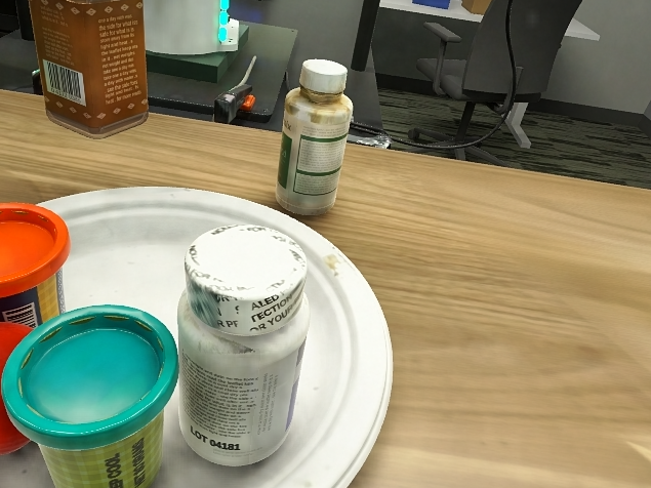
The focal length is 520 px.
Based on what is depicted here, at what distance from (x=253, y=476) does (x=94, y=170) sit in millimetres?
245

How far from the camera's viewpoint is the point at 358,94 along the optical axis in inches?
32.15

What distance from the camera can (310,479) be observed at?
7.09 inches

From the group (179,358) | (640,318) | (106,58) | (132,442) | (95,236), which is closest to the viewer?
(132,442)

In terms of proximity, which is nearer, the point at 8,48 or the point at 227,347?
the point at 227,347

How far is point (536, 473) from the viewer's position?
220 mm

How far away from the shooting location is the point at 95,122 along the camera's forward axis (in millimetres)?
271

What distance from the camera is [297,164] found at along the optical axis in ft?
1.057

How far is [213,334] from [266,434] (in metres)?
0.051

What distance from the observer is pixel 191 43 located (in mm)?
711

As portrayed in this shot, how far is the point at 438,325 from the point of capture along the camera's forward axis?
0.922 ft

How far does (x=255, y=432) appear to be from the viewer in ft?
0.615

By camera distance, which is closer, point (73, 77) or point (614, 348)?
point (73, 77)

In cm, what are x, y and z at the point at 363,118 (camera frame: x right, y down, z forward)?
(5.3, -18.1, 74.1)

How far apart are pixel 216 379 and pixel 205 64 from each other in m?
0.629

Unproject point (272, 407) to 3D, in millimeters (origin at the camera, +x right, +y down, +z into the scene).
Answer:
(-19, 57, 183)

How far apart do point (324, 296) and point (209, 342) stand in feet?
0.358
